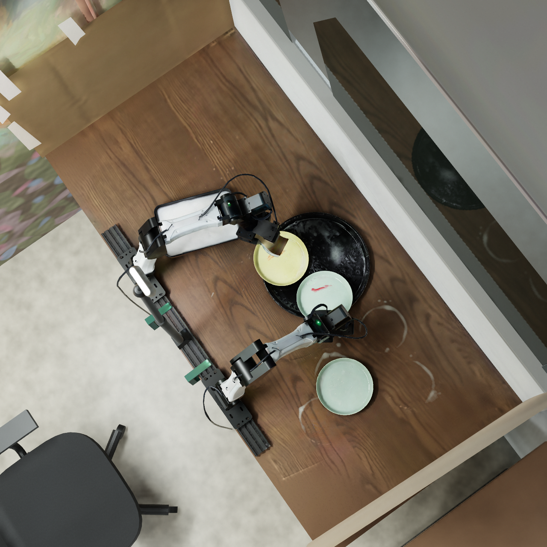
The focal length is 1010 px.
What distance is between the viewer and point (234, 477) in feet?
13.036

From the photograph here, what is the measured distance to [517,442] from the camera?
3790 millimetres

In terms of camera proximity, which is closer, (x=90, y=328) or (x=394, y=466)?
(x=394, y=466)

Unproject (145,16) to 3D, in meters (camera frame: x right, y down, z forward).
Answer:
(-0.394, -0.790, 3.108)

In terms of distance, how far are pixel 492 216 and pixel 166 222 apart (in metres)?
0.976

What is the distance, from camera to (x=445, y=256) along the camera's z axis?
2.968m

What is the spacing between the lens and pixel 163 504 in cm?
396.7

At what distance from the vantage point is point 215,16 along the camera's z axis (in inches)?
133.98

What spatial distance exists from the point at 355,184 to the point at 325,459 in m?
0.919

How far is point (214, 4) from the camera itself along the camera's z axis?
3.322 metres

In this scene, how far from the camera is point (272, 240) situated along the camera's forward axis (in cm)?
307.8

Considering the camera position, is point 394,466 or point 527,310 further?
point 394,466

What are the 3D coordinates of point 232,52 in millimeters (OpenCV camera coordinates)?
(-144, -772, 3529)

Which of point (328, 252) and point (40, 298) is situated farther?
point (40, 298)

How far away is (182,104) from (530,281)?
1.516 meters

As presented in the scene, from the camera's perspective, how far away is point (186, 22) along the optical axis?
3.311m

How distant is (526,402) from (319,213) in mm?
916
